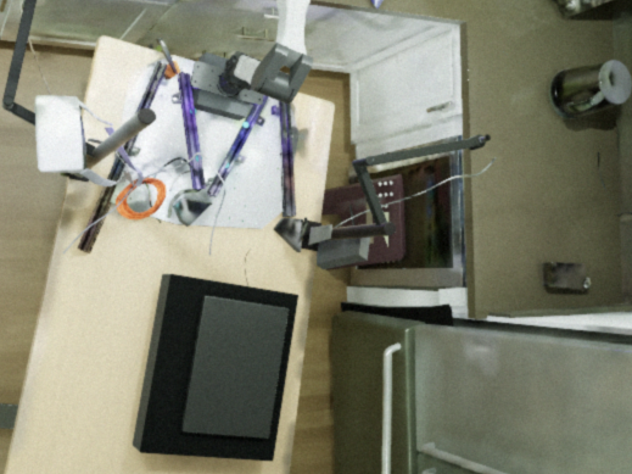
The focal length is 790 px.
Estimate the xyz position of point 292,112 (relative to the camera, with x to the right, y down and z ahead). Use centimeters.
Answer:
(-6.5, -35.2, 222.9)

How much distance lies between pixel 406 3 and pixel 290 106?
1.617 ft

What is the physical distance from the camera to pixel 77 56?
281.4 centimetres

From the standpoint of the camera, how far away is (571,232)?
261.4cm

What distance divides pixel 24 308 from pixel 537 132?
5.983 ft

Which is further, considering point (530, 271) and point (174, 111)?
point (530, 271)

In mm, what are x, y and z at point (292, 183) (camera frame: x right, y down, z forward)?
(-64, -149, 2190)

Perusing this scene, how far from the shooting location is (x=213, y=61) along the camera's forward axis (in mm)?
2067

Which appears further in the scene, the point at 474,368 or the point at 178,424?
the point at 474,368

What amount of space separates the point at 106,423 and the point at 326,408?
1369 millimetres

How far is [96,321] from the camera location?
1985mm

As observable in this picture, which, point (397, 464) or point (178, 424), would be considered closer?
point (178, 424)

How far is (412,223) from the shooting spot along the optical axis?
9.218 feet

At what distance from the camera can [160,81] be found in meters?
2.047

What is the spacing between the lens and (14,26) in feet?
8.011

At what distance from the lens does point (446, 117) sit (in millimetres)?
2579

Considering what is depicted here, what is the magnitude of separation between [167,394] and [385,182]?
4.102ft

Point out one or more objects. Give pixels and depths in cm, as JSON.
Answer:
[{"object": "dark grey slab", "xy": [213, 400], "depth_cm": 199.8}, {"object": "cabinet door", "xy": [398, 101], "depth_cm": 285.7}]
